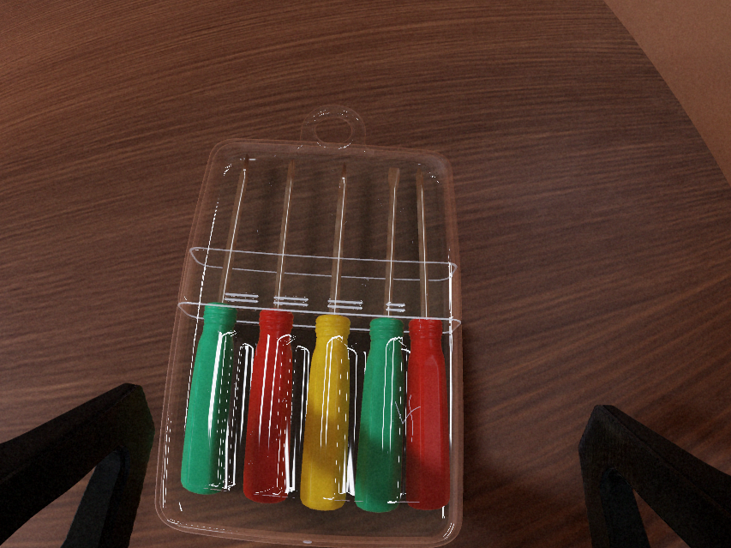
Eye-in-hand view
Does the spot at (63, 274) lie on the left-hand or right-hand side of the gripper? I'd say left.
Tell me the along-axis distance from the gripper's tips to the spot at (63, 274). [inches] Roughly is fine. 2 inches from the fingertips.
